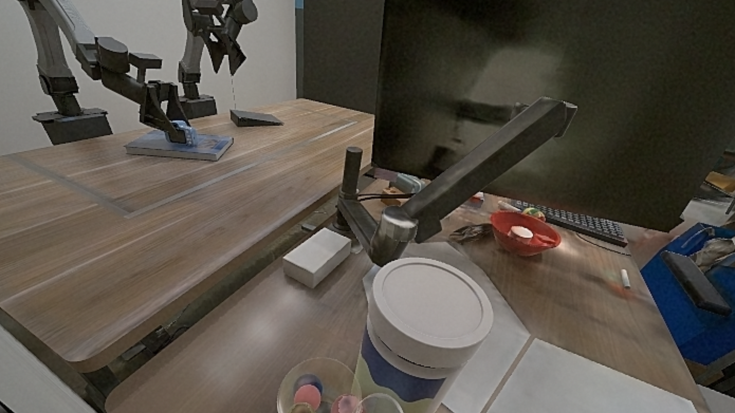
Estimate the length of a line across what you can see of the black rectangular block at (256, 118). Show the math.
True size ≈ 17.9 cm
Endpoints: (230, 118), (275, 118)
Size in the image = 275 - 230 = 45 px
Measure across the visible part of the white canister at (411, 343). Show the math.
True size ≈ 9.9 cm
Endpoints: (368, 313), (458, 376)
Size in the image = sqrt((458 - 368)^2 + (376 - 313)^2) = 110 px
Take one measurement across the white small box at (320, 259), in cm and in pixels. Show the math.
True size ≈ 8.3 cm
Endpoints: (303, 241), (331, 271)
Size in the image = sqrt((331 - 303)^2 + (271 - 241)^2) = 41 px
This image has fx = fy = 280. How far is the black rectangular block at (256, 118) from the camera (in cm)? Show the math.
Depth = focal length * true size / size in the image = 280 * 17.9 / 45 = 111.4 cm
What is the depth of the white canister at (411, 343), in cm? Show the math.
Depth = focal length * true size / size in the image = 280 * 9.9 / 110 = 25.2 cm
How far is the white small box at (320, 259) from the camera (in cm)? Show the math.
Depth = focal length * true size / size in the image = 280 * 8.3 / 41 = 56.7 cm
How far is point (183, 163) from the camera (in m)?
0.77
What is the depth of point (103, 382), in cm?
66.8
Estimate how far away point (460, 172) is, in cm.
40.5
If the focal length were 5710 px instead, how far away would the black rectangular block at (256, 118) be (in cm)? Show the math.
Depth = focal length * true size / size in the image = 5710 * 17.9 / 45 = 2271.3 cm
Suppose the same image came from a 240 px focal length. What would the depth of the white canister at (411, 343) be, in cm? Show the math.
Depth = focal length * true size / size in the image = 240 * 9.9 / 110 = 21.6 cm
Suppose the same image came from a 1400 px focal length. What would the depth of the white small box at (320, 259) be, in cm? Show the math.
Depth = focal length * true size / size in the image = 1400 * 8.3 / 41 = 283.4 cm
